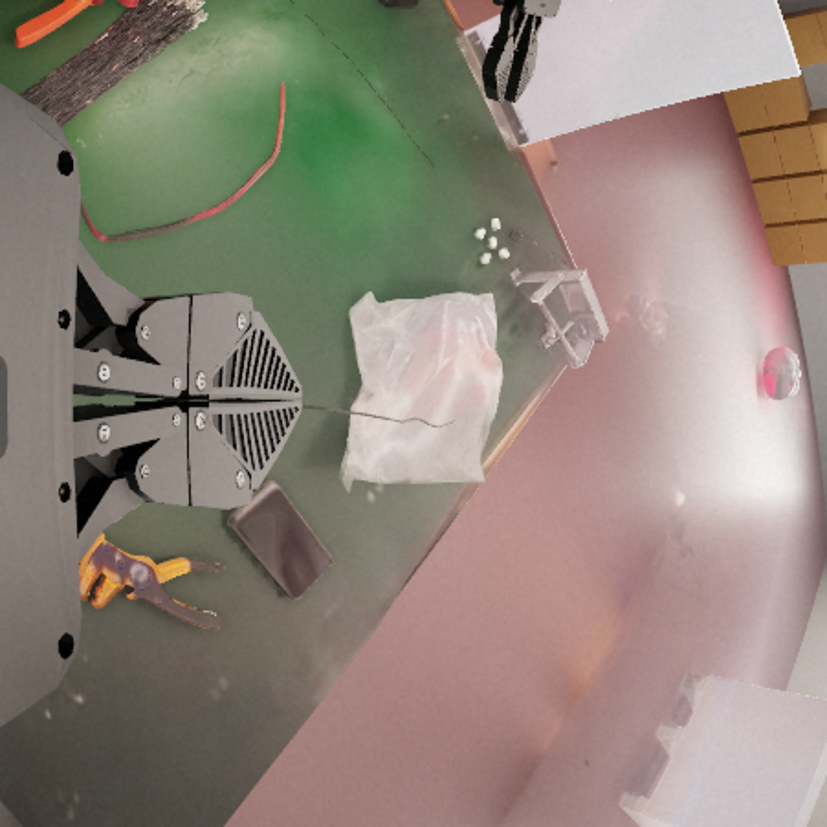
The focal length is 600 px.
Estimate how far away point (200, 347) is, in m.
0.134
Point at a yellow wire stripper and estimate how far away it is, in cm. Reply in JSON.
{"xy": [101, 554], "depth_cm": 48.5}
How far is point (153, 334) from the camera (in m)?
0.113
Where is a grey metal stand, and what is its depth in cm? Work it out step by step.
Location: (584, 338)
Endpoints: (545, 269), (587, 357)
Size in the image = √((587 − 545)² + (357 − 269)²) = 98 px
Actual size ≈ 15.7 cm
Depth = focal length × actual size ÷ size in the image = 600 × 15.7 ÷ 98 = 96.1 cm
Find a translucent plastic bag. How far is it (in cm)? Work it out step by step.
Location: (455, 378)
Endpoints: (418, 483), (427, 297)
Size in the image = √((427 − 418)² + (483 − 297)²) = 186 px
Actual size ≈ 25.0 cm
Depth = focal length × actual size ÷ size in the image = 600 × 25.0 ÷ 186 = 80.6 cm
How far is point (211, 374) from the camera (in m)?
0.140
